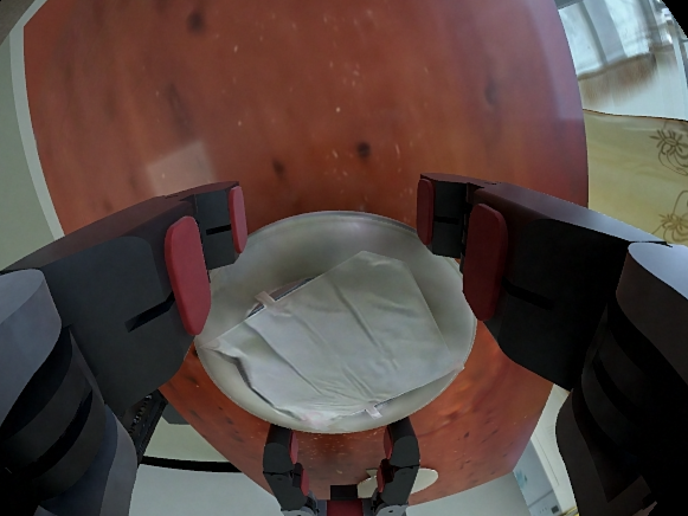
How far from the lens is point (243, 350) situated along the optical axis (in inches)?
8.23

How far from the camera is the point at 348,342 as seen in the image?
21.1 centimetres

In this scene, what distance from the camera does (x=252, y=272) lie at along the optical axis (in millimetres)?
178

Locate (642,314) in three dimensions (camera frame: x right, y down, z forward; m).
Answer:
(0.045, 0.009, 0.026)

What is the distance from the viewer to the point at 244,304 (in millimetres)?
189

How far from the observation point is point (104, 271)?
0.045 m

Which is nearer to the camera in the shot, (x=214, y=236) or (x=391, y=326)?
(x=214, y=236)

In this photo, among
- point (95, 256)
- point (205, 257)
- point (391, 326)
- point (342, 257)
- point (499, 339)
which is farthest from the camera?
point (391, 326)

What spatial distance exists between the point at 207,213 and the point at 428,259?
0.135m

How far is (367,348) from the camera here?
215mm

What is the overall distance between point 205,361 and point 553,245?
24.7 centimetres

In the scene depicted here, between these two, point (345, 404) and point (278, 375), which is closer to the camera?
point (278, 375)

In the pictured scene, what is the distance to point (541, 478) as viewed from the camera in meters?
0.611

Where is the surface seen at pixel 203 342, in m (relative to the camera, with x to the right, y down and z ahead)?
(-0.112, 0.069, 0.202)

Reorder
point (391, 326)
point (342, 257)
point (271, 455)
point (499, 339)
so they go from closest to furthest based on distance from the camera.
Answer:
point (499, 339)
point (342, 257)
point (391, 326)
point (271, 455)

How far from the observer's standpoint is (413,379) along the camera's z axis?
0.234m

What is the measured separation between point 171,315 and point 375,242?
0.131m

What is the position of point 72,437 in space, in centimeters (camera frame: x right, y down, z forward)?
(-4.2, 2.9, 2.3)

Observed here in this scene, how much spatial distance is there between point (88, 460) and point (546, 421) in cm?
124.5

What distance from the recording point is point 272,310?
0.194 meters

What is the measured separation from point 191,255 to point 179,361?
1.25 inches

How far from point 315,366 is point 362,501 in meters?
0.281

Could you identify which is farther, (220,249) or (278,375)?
(278,375)
